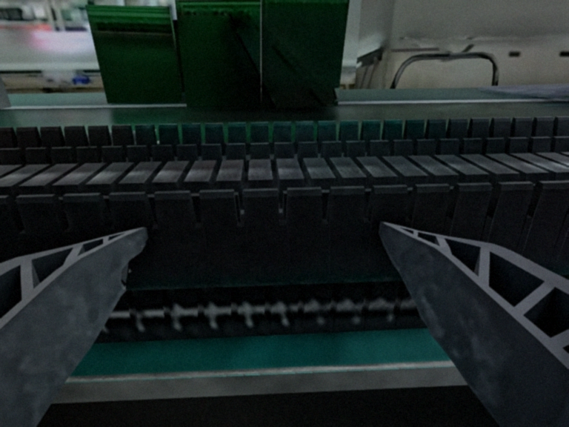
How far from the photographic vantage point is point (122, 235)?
0.338 feet

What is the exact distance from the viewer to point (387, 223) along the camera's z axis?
117 millimetres

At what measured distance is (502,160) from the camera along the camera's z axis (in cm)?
18.3

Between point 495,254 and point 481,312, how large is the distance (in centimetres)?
2.0

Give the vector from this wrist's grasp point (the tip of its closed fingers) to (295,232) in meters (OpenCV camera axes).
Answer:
(0.011, 0.001, 0.002)

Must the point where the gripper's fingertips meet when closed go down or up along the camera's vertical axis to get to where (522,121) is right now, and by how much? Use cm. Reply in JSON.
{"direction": "up", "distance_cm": 6.9}

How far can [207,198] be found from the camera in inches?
4.49

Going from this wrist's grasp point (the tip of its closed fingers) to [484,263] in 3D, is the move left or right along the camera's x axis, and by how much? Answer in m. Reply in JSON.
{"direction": "right", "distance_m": 0.053}

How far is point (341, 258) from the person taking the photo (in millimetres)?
128

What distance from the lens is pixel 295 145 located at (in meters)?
0.23

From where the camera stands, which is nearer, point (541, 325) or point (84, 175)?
point (541, 325)

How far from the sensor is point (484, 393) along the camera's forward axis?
2.69 inches

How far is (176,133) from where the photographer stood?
22.1 centimetres

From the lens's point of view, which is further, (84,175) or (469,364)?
(84,175)

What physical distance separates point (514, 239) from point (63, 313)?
0.15m

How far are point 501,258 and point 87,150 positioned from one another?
217 mm

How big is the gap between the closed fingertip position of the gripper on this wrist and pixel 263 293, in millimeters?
40

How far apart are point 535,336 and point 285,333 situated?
0.374ft

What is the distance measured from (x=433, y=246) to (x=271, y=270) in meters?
0.06

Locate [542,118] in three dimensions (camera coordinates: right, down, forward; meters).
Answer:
(0.178, -0.065, 0.231)

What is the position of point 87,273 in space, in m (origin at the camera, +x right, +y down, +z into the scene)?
(-0.048, 0.015, 0.082)

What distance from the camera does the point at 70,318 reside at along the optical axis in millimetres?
76

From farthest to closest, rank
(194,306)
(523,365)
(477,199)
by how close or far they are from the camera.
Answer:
1. (194,306)
2. (477,199)
3. (523,365)

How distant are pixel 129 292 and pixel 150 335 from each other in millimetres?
23

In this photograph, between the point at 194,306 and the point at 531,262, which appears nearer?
the point at 531,262

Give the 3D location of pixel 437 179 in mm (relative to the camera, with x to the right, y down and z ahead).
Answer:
(74, -16, 163)

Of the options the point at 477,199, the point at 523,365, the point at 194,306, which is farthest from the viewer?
the point at 194,306
